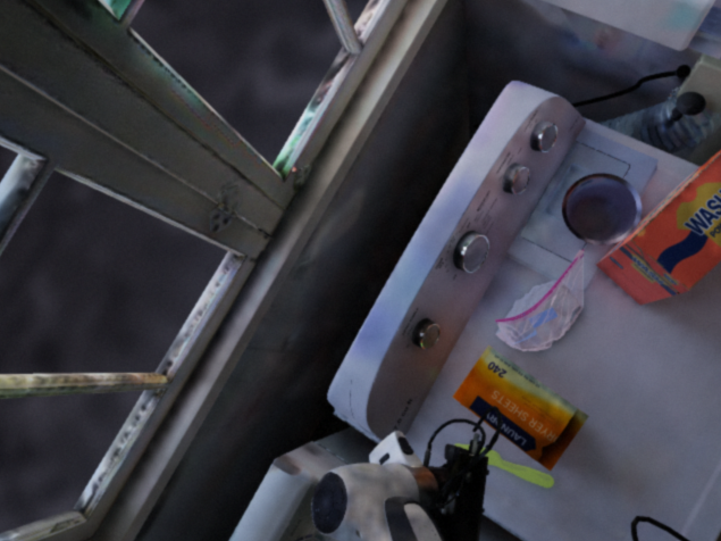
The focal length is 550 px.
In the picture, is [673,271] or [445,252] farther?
[445,252]

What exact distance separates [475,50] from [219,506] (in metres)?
1.290

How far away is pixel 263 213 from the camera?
884 mm

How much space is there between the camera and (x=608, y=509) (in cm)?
91.5

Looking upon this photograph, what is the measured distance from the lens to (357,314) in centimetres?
166.3

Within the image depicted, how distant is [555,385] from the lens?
966 millimetres

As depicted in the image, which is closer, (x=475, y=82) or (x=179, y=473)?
(x=179, y=473)

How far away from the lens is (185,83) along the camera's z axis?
0.597 m

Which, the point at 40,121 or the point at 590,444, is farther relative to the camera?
the point at 590,444

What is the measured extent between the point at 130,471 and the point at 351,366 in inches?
16.12

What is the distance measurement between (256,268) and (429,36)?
1.875 feet

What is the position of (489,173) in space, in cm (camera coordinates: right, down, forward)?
(21.1, -15.9, 89.5)

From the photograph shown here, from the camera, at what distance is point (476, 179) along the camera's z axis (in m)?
0.894

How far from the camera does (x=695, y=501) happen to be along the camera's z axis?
890 mm

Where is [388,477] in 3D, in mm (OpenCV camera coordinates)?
(36, 265, 701)

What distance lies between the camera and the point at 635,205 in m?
0.927

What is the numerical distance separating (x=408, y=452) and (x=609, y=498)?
392 millimetres
